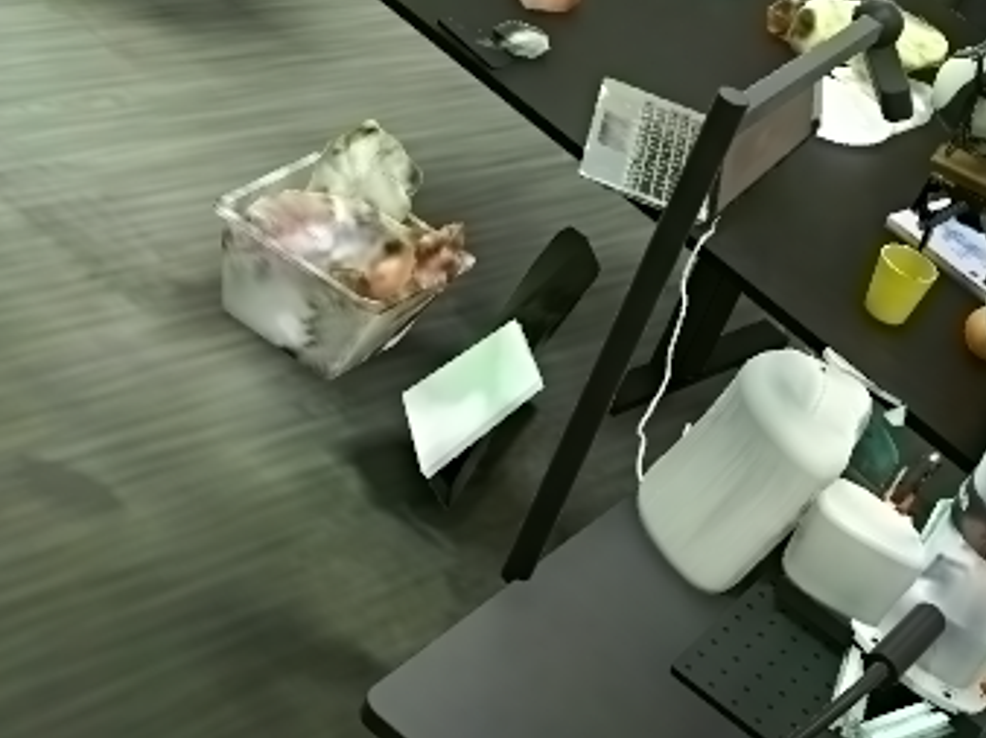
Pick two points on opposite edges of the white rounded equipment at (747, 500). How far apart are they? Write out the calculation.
Real size ≈ 28.2 cm
Opposite edges: (677, 577), (863, 374)
Size in pixels = √((863 - 677)² + (577 - 374)²) = 275 px
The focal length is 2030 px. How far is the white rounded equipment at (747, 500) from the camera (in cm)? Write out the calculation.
Distance = focal length · real size / size in pixels = 2030 · 28.2 / 275 = 208.2 cm
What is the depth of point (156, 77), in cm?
394.8
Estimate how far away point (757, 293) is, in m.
2.583
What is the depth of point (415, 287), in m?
3.267
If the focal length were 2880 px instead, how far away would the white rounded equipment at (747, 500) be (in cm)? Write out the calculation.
Distance = focal length · real size / size in pixels = 2880 · 28.2 / 275 = 295.3 cm
